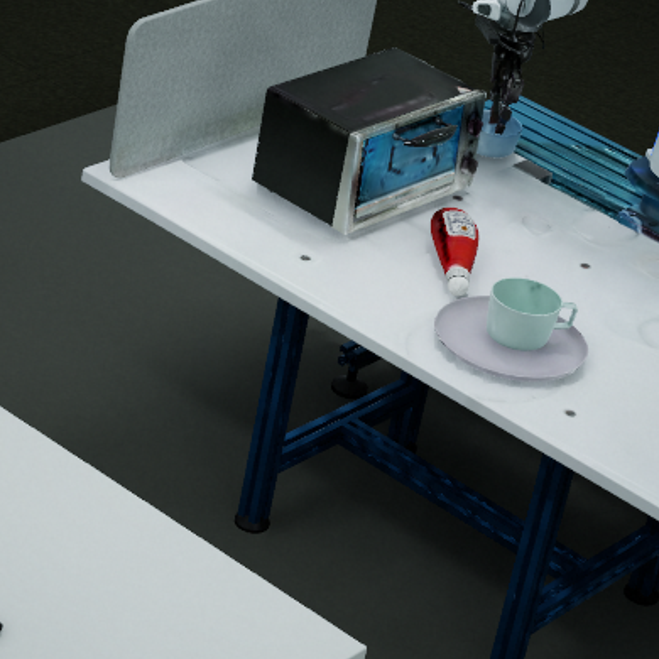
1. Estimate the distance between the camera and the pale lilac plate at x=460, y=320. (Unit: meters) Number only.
4.52
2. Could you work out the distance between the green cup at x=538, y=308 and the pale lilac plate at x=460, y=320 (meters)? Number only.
0.14
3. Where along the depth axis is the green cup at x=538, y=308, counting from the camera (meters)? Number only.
4.53
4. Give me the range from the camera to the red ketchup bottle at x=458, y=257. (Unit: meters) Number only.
4.62
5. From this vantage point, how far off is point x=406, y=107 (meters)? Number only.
4.75
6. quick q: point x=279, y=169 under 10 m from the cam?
yes
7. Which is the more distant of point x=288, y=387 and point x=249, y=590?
point x=288, y=387
